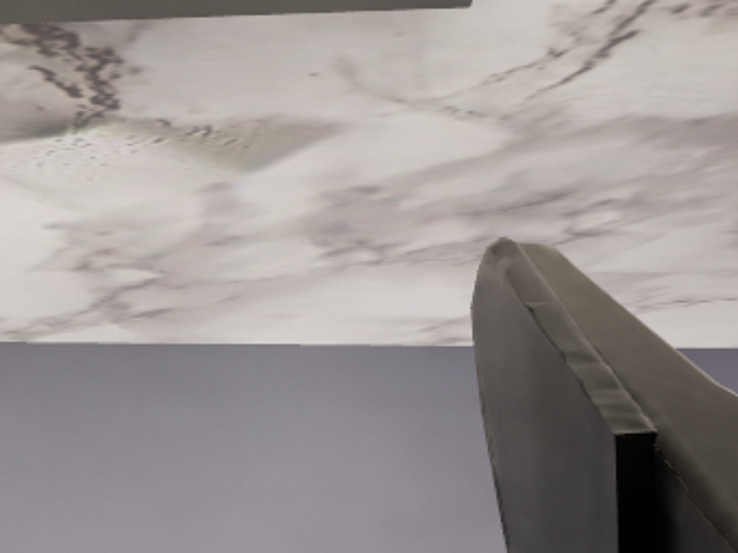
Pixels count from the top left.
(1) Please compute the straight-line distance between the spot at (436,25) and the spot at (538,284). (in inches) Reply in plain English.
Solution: ~1.8 inches
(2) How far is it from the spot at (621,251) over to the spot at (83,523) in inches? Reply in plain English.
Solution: About 8.8 inches.
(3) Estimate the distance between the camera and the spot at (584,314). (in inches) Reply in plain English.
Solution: Estimated at 5.0 inches.
